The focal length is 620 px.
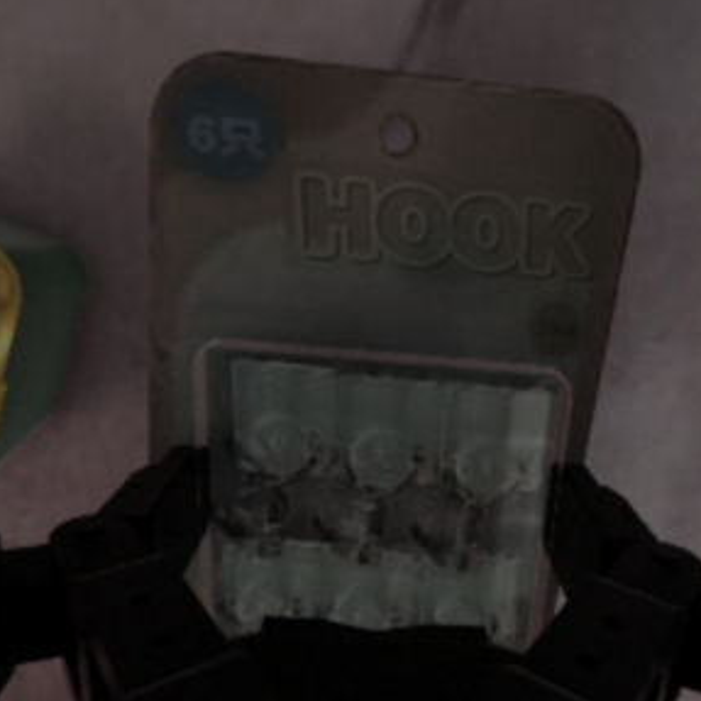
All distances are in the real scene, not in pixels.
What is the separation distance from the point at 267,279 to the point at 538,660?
0.311ft

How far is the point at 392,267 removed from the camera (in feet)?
0.446

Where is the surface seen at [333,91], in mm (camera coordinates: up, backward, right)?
(53, -128, -3)

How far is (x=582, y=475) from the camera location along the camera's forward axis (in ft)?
0.435

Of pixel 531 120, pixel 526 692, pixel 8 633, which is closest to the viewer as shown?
pixel 526 692

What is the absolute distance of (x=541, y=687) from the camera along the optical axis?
61 millimetres

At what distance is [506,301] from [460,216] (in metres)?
0.021

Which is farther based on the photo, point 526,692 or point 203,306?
point 203,306

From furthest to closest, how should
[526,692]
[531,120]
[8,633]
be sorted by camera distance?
[531,120] → [8,633] → [526,692]

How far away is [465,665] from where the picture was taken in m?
0.076

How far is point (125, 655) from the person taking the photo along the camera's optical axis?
6.8 cm

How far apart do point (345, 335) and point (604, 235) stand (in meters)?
0.060

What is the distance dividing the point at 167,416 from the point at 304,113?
2.92 inches

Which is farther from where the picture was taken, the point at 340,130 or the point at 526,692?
the point at 340,130

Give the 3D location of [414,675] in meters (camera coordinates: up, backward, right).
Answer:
(-0.039, -0.074, 0.008)

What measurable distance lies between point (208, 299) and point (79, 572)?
2.58 inches

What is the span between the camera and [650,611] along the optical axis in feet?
0.253

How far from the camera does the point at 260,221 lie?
0.135 metres

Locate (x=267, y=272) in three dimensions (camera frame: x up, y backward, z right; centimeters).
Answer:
(1.7, -13.8, -1.8)

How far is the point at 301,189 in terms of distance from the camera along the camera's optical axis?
133 millimetres

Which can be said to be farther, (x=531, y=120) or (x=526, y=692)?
(x=531, y=120)

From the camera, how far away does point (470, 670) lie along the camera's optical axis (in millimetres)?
75

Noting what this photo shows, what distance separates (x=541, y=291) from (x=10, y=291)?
13.2 cm
